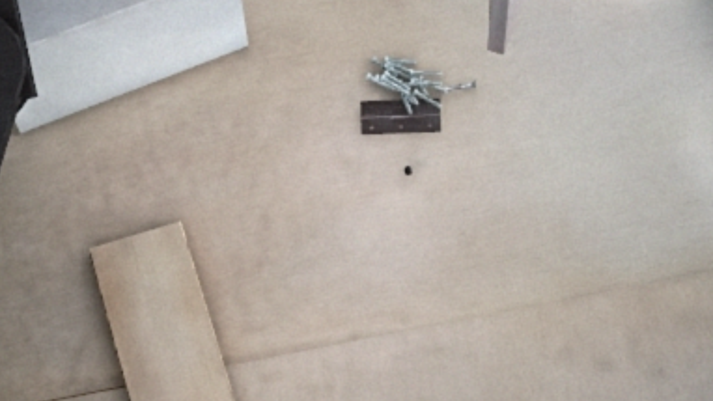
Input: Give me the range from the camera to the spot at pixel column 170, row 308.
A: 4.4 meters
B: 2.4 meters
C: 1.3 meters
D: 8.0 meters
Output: C
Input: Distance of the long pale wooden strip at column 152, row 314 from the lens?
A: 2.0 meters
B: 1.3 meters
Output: B
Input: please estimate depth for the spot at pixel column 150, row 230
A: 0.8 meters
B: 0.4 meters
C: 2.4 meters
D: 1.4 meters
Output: D
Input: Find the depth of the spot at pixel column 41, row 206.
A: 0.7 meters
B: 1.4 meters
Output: B
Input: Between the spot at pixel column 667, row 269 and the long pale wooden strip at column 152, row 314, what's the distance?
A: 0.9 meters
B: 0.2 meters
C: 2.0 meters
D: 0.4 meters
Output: D
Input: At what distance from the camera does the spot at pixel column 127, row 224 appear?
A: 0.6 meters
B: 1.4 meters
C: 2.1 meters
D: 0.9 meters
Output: B
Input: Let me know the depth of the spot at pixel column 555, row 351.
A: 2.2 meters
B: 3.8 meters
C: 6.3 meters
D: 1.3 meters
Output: D
